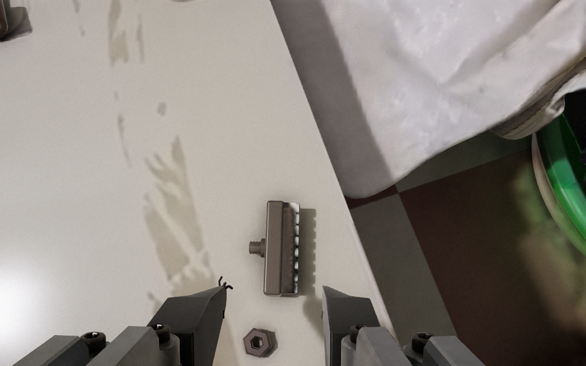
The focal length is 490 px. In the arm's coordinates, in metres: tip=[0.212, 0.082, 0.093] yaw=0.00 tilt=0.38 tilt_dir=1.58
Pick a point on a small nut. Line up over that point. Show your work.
Small nut: at (250, 349)
Spot straight below the gripper: (276, 300)
Offset right in the image ≈ -0.010 m
Offset up in the image ≈ -0.020 m
Image right, in the arm's axes = (cos(yaw), sin(yaw)) = (cos(0.00), sin(0.00)) = (1.000, 0.000)
Image up, in the arm's axes = (-sin(yaw), cos(yaw)) = (0.000, 1.000)
Move = offset right × image right + offset up × image up = -0.010 × (1.000, 0.000) + (-0.020) × (0.000, 1.000) = (-0.010, -0.020) m
Target = tip + move = (0.212, 0.082) + (-0.010, -0.020) = (0.202, 0.062) m
Distance to move = √((-0.010)² + (-0.020)²) = 0.022 m
Lined up before the move (within 0.02 m)? 0.022 ≥ 0.02, so no
